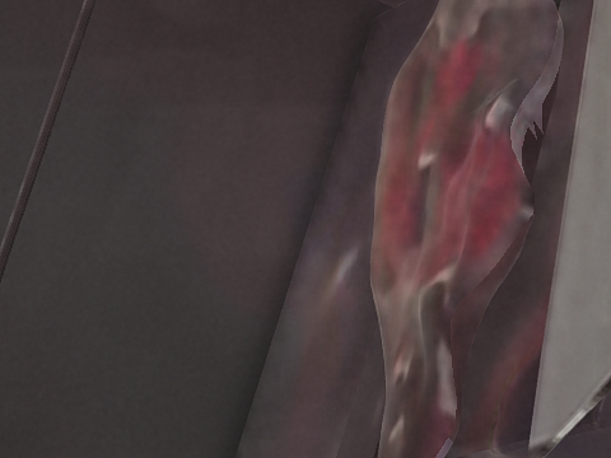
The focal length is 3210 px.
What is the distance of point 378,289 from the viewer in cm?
63.5

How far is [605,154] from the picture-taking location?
0.530 meters

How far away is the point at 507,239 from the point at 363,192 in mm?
403

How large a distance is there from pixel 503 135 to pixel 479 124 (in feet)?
0.045

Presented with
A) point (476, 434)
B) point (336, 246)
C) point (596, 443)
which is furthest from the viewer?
point (336, 246)

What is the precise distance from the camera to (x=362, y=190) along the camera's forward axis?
38.38 inches

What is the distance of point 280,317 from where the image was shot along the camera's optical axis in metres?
1.004

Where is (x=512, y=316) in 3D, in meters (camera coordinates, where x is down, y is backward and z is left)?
(0.017, -0.615, -0.040)

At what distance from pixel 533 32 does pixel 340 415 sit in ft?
1.129

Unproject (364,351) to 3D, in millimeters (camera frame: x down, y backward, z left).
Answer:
(35, -916, -17)

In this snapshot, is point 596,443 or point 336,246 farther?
point 336,246

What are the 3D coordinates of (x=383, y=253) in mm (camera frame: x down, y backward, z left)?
(5, -631, -15)

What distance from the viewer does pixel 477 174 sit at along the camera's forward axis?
22.94 inches

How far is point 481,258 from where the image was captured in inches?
22.59

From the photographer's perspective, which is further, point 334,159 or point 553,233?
point 334,159

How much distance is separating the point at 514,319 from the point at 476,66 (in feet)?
0.163

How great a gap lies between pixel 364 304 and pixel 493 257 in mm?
360

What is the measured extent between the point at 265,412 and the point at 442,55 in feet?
1.242

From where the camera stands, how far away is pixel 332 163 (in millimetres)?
1013

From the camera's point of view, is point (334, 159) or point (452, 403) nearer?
point (452, 403)

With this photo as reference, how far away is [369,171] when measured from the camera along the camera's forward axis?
97.5cm

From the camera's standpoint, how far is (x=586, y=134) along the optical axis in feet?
1.791

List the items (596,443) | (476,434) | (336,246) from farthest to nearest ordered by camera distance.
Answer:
1. (336,246)
2. (476,434)
3. (596,443)
